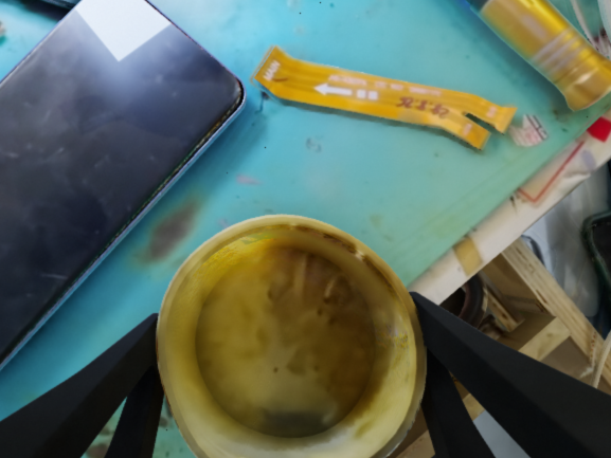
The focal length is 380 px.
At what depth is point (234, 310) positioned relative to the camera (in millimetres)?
126

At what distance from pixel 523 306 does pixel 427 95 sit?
0.536 feet

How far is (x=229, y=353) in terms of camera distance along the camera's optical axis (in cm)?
12.5

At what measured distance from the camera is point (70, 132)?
14.1 centimetres

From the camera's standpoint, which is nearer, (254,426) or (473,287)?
(254,426)

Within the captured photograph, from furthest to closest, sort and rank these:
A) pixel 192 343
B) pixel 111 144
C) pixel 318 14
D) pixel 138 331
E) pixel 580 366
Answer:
1. pixel 580 366
2. pixel 318 14
3. pixel 111 144
4. pixel 192 343
5. pixel 138 331

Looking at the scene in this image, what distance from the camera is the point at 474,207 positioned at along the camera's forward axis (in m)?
0.16

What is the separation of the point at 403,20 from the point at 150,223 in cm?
13.7

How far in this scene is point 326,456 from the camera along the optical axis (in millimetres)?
105

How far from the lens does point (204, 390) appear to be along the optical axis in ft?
0.39

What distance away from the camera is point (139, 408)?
96 mm

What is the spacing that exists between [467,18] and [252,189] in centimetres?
11.7

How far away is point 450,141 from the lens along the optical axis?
0.527ft

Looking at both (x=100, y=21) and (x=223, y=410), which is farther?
(x=100, y=21)

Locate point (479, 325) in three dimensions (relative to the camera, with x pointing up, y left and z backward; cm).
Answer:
(-5.4, -9.6, -21.9)

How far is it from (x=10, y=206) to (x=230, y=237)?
97 millimetres

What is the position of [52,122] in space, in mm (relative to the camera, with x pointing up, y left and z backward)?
(41, 98, -140)
